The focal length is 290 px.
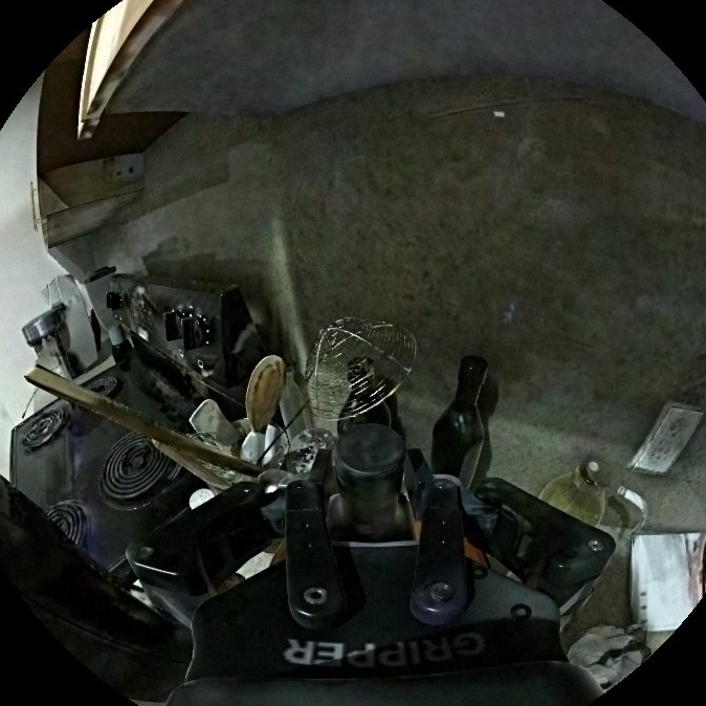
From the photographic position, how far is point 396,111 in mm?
240

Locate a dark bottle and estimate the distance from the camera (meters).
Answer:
(465, 432), 0.309 meters

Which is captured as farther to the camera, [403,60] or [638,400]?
[638,400]

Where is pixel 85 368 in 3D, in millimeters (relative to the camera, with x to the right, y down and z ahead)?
(-1102, 68, 839)

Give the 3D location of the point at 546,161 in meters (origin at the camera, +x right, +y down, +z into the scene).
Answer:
(0.184, -0.183, 0.192)

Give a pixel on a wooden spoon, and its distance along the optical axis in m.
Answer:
(261, 400), 0.325 m

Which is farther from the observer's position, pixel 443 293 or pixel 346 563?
pixel 443 293

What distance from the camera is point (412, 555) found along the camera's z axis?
0.210 feet

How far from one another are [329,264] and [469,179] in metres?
0.21

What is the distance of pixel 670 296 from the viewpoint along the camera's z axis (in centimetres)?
16.5

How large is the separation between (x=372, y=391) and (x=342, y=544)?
30.6 centimetres

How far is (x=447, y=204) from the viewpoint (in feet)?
0.88

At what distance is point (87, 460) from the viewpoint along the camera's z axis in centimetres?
43.4

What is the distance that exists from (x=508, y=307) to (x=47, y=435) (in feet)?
3.48

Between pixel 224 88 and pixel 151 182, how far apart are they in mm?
564

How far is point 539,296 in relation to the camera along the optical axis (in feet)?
0.84

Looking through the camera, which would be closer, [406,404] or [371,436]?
[371,436]

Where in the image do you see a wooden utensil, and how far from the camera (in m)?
(170, 439), 0.205 m

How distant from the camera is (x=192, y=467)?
0.758 feet

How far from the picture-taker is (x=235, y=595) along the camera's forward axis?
4.7 cm
